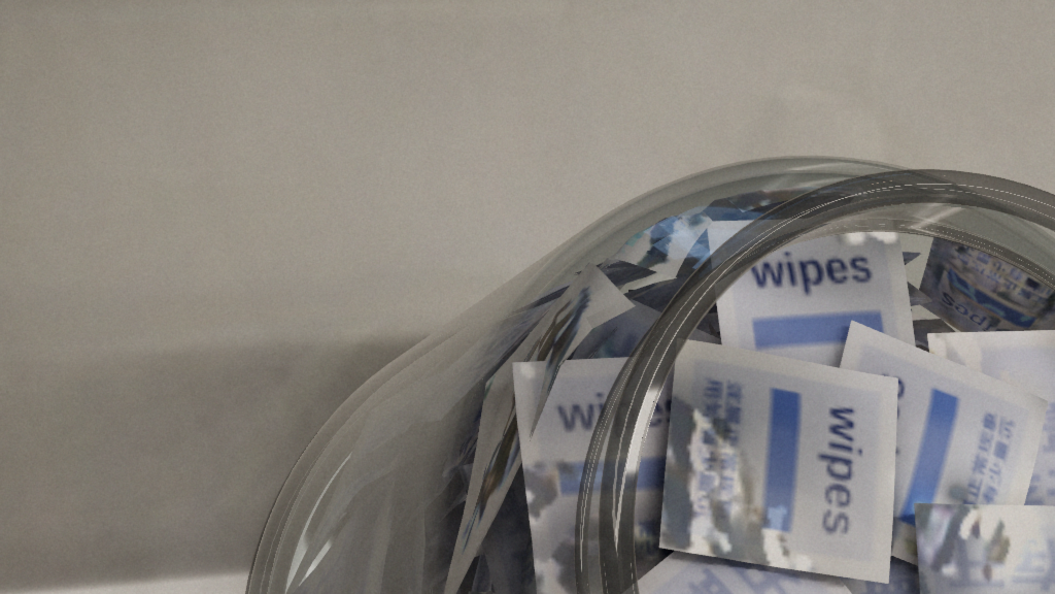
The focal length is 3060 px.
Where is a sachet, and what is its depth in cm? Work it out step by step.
Location: (800, 435)
Edge pixels: (667, 443), (894, 477)
Apparent span = √((894 − 667)² + (477 − 443)²) = 230 px
Physical span ≈ 5.6 cm
Distance = focal length × physical span ÷ apparent span = 3060 × 5.6 ÷ 230 = 74.5 cm
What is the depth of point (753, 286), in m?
0.75
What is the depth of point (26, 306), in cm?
87.8
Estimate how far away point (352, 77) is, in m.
0.93
